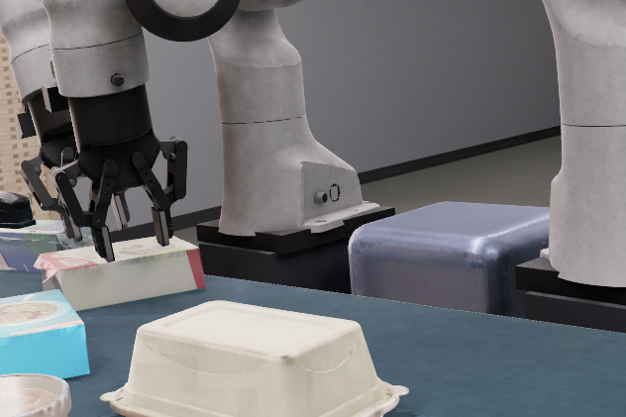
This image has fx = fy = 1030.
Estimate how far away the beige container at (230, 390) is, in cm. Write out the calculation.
Real size: about 17.6 cm
Edges: (132, 355), (390, 395)
Size in pixels = sqrt((390 - 132)^2 + (395 - 355)^2) = 261 px
Distance = focal length * real size / size in pixels = 1030 * 17.6 / 261 = 69.5 cm
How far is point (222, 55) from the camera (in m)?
1.294
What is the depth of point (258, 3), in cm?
125.7
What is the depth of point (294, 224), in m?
1.277
